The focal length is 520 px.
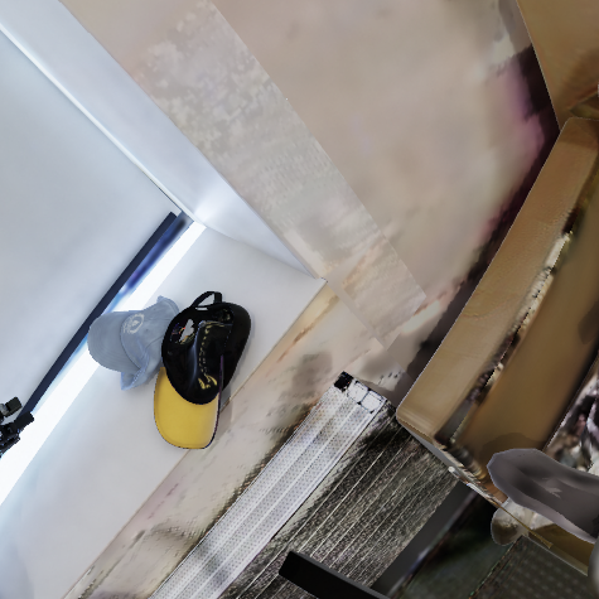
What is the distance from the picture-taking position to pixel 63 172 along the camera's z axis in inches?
37.08

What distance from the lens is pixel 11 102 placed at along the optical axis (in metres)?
0.83

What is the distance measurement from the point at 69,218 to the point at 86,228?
4.3cm

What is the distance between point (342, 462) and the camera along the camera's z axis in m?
0.82

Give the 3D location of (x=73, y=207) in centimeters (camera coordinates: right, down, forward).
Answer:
(-45.8, -18.3, 97.9)

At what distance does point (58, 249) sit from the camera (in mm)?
983

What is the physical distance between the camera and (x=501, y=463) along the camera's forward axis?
593 mm

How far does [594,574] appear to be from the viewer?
0.47 meters

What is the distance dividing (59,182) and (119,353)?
0.36 metres

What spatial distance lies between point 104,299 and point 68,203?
22.1cm

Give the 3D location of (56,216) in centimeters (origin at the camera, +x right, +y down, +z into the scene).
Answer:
(-48.9, -16.3, 96.0)

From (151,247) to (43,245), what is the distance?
0.793ft

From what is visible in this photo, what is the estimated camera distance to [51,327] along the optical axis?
3.341 feet

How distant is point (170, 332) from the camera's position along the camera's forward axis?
35.21 inches

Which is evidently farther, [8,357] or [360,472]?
[8,357]

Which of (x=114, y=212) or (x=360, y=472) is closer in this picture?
(x=360, y=472)
